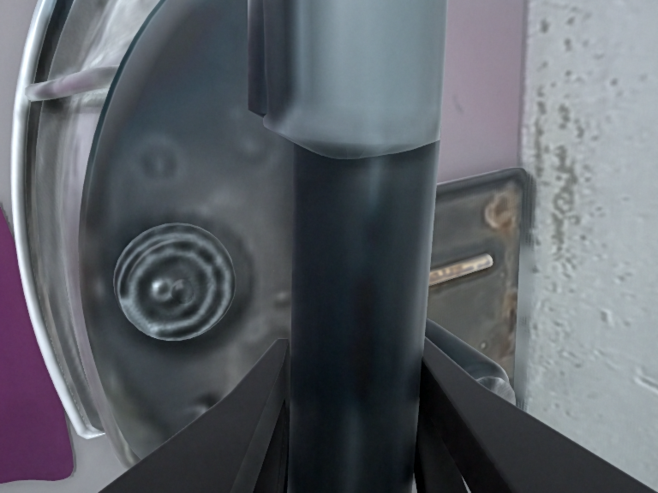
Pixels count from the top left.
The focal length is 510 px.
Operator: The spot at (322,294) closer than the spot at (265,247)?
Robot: yes
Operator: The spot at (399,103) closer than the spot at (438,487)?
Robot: yes
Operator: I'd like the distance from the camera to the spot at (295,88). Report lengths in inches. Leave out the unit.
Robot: 3.0
